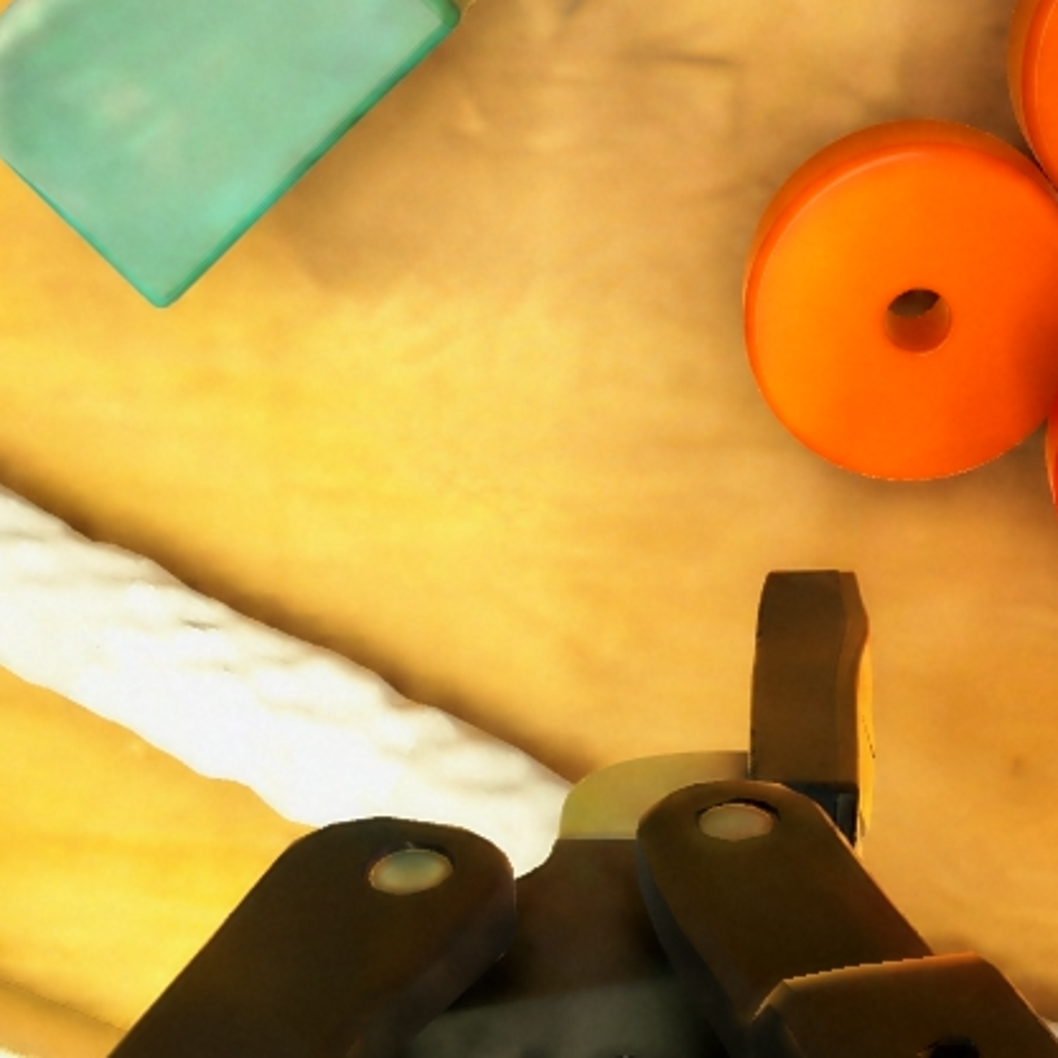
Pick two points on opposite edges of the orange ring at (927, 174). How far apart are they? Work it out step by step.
Real size ≈ 3.8 cm
Opposite edges: (916, 120), (916, 480)
Apparent size = 480 − 120 = 360 px
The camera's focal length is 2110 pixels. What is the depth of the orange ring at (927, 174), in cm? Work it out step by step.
Depth = focal length × real size ÷ apparent size = 2110 × 3.8 ÷ 360 = 22.3 cm
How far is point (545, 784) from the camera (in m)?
0.25
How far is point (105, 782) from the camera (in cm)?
25.9
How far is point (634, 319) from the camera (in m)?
0.23
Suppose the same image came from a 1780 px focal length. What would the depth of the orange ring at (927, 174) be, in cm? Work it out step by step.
Depth = focal length × real size ÷ apparent size = 1780 × 3.8 ÷ 360 = 18.8 cm
